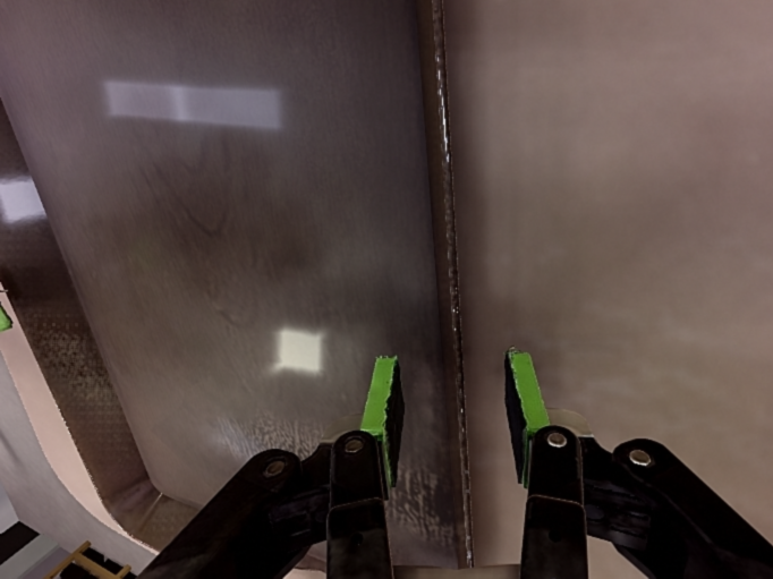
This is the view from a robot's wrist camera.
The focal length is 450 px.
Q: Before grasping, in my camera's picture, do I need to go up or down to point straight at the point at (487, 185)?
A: It's up.
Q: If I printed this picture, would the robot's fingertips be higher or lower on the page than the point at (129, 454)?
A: The robot's fingertips are higher in the picture.
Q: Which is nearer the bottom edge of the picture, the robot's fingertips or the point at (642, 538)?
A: The point at (642, 538) is closer to the bottom edge than the robot's fingertips.
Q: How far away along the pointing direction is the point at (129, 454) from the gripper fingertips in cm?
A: 11.2cm from the fingertips.
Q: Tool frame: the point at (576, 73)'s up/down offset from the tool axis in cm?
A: Target offset 10.3cm up.
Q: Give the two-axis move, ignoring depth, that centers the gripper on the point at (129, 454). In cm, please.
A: That's 23.1cm left and 15.3cm down.
